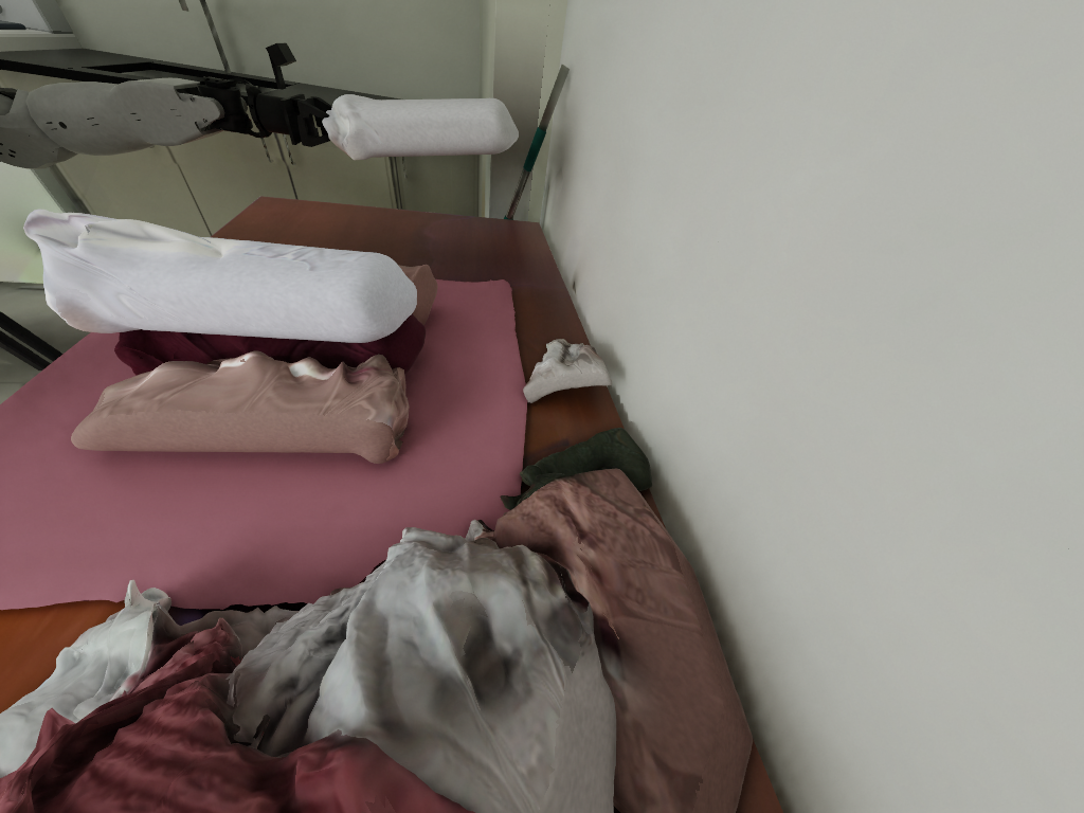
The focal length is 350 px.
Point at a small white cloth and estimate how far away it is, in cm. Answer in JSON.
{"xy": [576, 365], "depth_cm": 54.5}
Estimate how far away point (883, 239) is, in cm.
21.7
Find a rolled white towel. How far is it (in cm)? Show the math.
Pixel: (368, 130)
Edges: (325, 127), (516, 127)
Size in the image = 516 - 325 = 191 px
Physical size ≈ 35.8 cm
Distance from the camera = focal length · physical size / size in the image = 350 · 35.8 / 191 = 65.6 cm
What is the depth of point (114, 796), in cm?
14.5
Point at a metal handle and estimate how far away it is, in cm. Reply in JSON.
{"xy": [535, 154], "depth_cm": 97.9}
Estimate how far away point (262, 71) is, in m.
1.786
